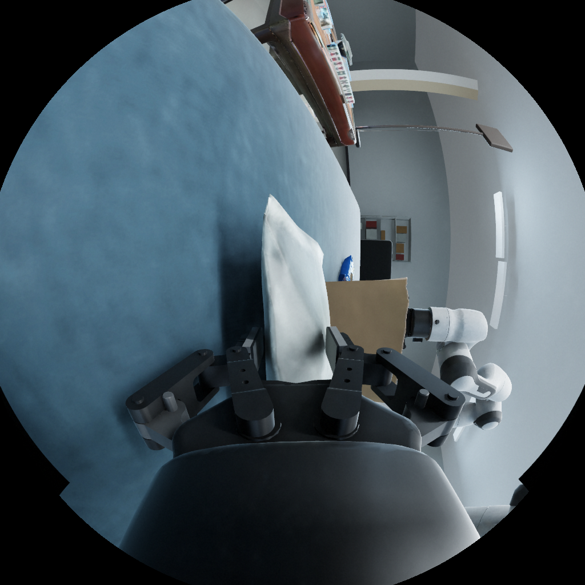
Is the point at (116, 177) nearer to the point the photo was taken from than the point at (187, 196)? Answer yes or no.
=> Yes.
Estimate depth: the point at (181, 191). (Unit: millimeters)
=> 96 mm.
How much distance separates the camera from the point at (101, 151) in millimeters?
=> 48 mm.
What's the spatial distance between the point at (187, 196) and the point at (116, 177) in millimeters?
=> 44 mm.
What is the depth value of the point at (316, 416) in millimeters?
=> 62 mm.
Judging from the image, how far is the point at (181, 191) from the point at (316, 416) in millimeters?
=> 123 mm.
